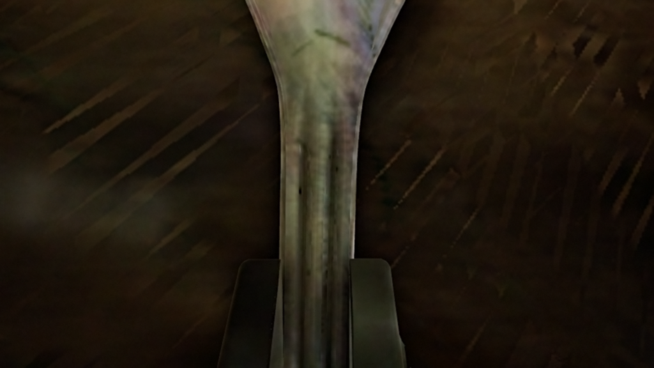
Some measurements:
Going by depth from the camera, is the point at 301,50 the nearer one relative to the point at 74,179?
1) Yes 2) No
1
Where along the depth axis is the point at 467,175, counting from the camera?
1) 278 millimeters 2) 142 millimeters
2
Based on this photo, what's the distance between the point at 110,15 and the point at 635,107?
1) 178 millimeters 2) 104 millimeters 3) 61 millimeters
2
